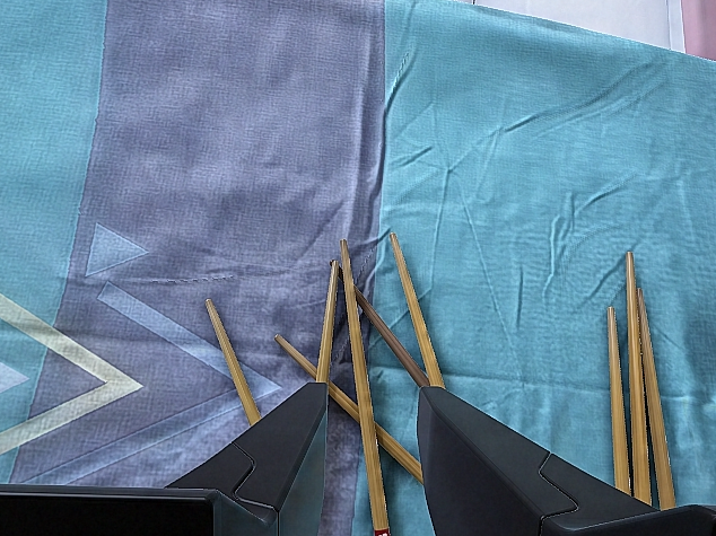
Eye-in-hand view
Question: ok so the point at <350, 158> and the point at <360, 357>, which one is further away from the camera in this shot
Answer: point at <350, 158>

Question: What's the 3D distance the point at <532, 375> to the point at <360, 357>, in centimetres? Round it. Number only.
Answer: 10

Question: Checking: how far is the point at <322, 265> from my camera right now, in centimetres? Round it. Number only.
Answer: 33

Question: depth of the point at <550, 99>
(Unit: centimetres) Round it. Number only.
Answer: 38

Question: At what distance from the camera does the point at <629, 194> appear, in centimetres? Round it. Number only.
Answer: 37

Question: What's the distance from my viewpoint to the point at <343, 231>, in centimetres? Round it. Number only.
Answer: 34

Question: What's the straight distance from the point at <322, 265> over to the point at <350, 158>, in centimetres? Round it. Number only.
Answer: 7

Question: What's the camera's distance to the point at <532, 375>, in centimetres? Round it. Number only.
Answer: 33

